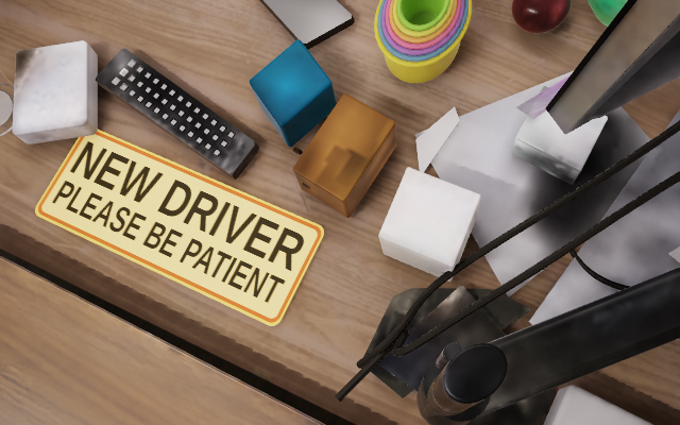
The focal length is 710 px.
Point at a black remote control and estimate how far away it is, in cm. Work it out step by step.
Location: (188, 123)
Edges: (164, 131), (190, 95)
Span in pixels = sqrt((190 - 164)**2 + (131 - 95)**2) = 44 px
True span ~ 4.3 cm
Depth = focal length * true span / span in pixels = 710 * 4.3 / 44 = 69.4 cm
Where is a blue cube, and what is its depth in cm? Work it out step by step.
Location: (294, 114)
Edges: (271, 62), (317, 124)
Span in pixels = sqrt((317 - 271)**2 + (124 - 62)**2) = 77 px
True span ~ 7.3 cm
Depth = focal length * true span / span in pixels = 710 * 7.3 / 77 = 67.3 cm
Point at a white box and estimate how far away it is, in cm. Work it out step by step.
Location: (421, 239)
Edges: (390, 208), (467, 239)
Span in pixels = sqrt((467 - 390)**2 + (239 - 208)**2) = 83 px
True span ~ 6.7 cm
Depth = focal length * true span / span in pixels = 710 * 6.7 / 83 = 57.3 cm
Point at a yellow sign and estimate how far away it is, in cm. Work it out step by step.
Location: (92, 185)
Edges: (155, 271), (201, 174)
Span in pixels = sqrt((201 - 155)**2 + (271 - 174)**2) = 107 px
True span ~ 10.1 cm
Depth = focal length * true span / span in pixels = 710 * 10.1 / 107 = 67.0 cm
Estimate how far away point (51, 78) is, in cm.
69.5
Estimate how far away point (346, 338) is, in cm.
62.0
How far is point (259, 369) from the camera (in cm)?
61.9
